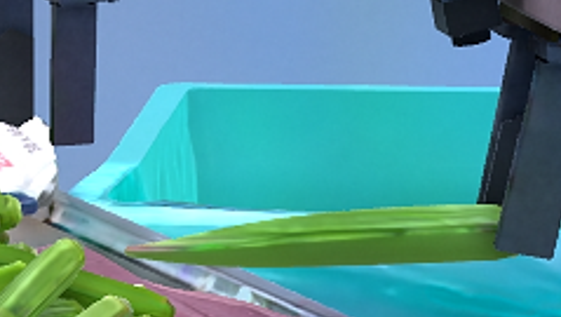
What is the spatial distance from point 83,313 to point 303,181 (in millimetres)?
1063

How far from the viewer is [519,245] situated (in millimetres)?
2040

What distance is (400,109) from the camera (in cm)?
359.7

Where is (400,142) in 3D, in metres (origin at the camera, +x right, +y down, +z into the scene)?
(0.089, -0.012, 3.598)

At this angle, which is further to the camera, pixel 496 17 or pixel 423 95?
pixel 423 95

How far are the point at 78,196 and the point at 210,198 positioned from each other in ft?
1.529

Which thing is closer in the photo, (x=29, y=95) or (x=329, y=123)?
(x=29, y=95)

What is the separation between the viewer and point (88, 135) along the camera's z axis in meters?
2.785

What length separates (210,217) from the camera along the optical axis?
3.103 m

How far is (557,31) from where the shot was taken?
6.578 ft

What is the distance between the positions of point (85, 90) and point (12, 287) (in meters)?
0.218

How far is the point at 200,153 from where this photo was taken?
3605 mm

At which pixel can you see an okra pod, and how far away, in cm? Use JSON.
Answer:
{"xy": [381, 243], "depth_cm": 202.8}

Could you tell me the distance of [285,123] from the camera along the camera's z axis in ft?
11.826

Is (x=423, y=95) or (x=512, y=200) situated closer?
(x=512, y=200)

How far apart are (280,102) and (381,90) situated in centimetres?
7.6

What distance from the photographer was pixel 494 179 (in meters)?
2.064

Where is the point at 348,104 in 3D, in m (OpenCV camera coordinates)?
(0.051, -0.040, 3.599)
